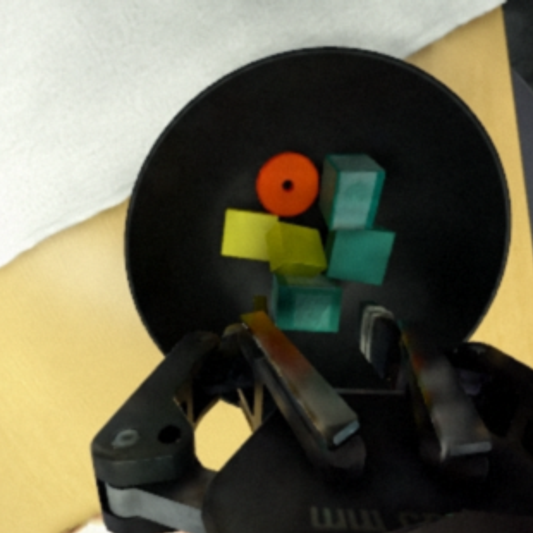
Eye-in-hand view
open gripper how much for the thick yellow block @ (305,250)?
A) 32mm B) 53mm
A
How far does the plain green block @ (356,260) lie from the point of view of this shot?
A) 94mm B) 177mm C) 50mm
B
How much is the width of the teal-green block @ (355,205)?
A) 63mm B) 32mm
B
For the yellow block @ (251,239) and the teal-green block @ (355,205), which is farther from the camera?
A) the teal-green block B) the yellow block
B
Find the depth of the green block @ (291,303).
A) 334mm B) 174mm C) 641mm
B
